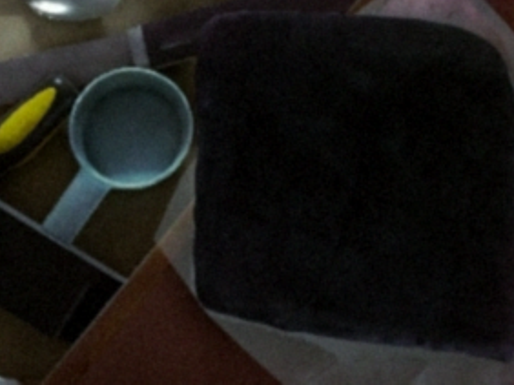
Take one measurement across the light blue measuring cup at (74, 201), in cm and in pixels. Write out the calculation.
True size ≈ 16.1 cm
Opposite edges: (7, 310), (154, 73)
Size in pixels = √((154 - 7)² + (310 - 73)²) = 279 px
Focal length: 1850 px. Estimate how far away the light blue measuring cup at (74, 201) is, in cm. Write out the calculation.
Depth = focal length × true size / size in pixels = 1850 × 16.1 / 279 = 106.8 cm
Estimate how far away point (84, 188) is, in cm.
105.2
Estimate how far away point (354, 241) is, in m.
0.910
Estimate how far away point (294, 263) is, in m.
0.906
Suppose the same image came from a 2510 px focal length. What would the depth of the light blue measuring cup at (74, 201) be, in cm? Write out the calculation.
Depth = focal length × true size / size in pixels = 2510 × 16.1 / 279 = 144.8 cm
